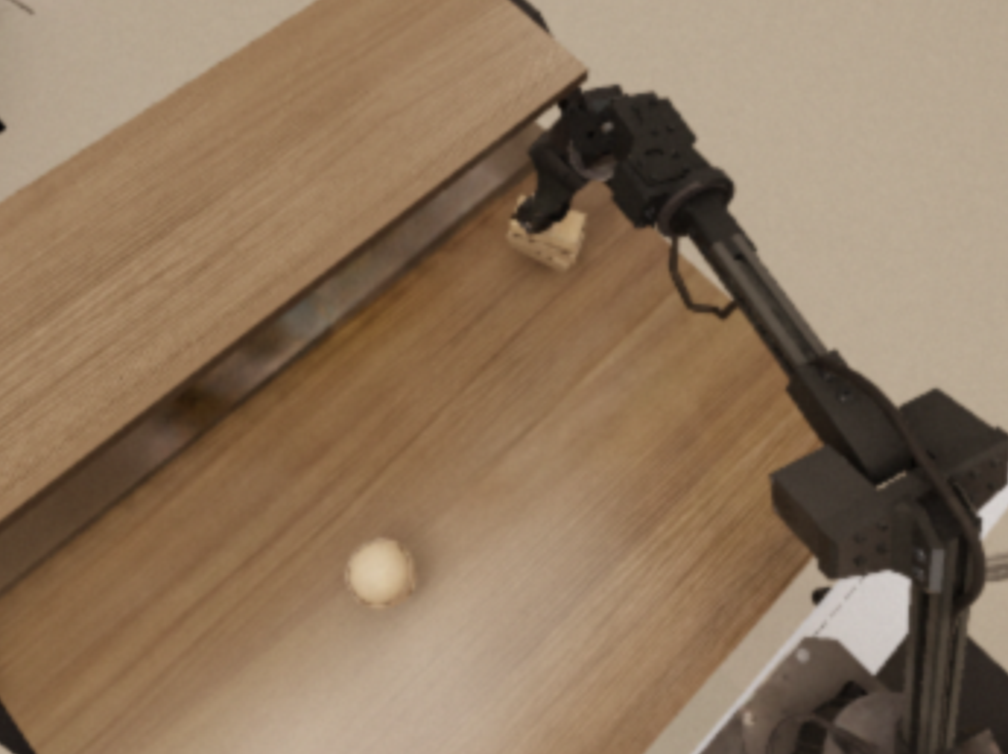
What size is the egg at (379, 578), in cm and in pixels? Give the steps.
True size ≈ 4.3 cm
Opposite edges: (379, 540), (379, 604)
Apparent size = 604 − 540 = 64 px
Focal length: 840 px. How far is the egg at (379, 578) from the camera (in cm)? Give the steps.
Distance = focal length × true size ÷ apparent size = 840 × 4.3 ÷ 64 = 56.4 cm
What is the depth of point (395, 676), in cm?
62.7
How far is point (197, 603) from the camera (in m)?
0.638
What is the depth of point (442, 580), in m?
0.656
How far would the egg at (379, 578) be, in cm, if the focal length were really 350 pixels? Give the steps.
Distance = focal length × true size ÷ apparent size = 350 × 4.3 ÷ 64 = 23.5 cm
